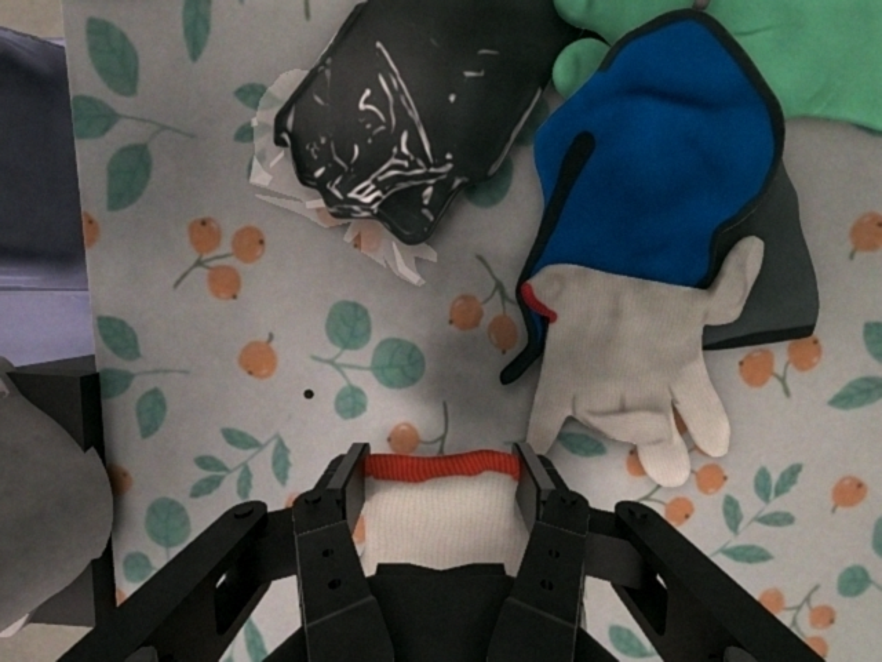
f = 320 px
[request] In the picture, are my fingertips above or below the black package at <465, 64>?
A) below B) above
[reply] A
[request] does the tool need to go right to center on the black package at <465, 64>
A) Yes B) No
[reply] A
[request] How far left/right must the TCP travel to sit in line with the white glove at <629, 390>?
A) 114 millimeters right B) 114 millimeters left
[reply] A
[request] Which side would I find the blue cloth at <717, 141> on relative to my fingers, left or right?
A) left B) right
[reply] B
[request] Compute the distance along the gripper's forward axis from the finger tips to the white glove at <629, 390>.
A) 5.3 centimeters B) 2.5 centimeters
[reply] A
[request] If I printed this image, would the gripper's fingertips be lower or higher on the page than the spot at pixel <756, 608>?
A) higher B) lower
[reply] A
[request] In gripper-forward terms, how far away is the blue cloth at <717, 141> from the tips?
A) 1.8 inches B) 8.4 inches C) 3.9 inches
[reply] A
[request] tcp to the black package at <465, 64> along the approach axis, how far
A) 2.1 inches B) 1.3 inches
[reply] A
